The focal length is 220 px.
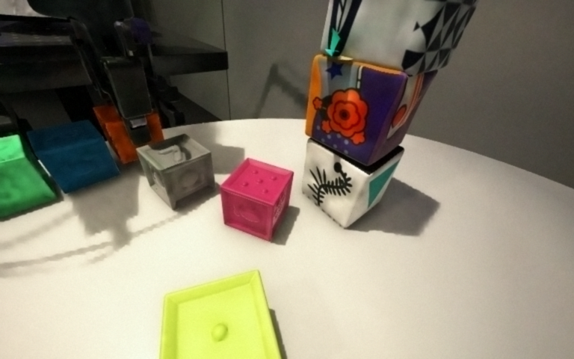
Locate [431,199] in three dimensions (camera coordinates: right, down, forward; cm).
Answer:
(19.5, 2.7, 29.3)

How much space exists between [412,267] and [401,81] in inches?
6.70

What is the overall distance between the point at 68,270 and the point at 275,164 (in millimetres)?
235

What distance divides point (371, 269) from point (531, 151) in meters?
0.865

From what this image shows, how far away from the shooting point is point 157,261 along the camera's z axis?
190 millimetres

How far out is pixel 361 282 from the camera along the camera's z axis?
193mm

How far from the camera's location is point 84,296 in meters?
0.163

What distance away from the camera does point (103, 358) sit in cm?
13.7

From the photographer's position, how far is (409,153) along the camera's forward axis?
386 mm

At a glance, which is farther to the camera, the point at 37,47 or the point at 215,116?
the point at 215,116

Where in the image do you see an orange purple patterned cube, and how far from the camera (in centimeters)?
(363,107), 16.9 centimeters

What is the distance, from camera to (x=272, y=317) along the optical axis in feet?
0.540

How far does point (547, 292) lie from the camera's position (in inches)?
8.01

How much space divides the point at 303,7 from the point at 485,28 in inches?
29.10

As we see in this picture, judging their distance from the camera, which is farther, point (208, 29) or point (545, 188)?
point (208, 29)

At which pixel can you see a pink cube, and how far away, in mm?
[248, 193], 193 mm

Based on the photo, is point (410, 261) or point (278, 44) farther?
point (278, 44)

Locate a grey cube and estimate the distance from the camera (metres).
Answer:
[168, 170], 0.206 metres

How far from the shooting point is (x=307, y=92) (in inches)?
47.46

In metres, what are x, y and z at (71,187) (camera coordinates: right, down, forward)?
(-0.238, 0.009, 0.239)

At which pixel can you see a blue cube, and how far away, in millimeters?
(87, 161), 239 millimeters
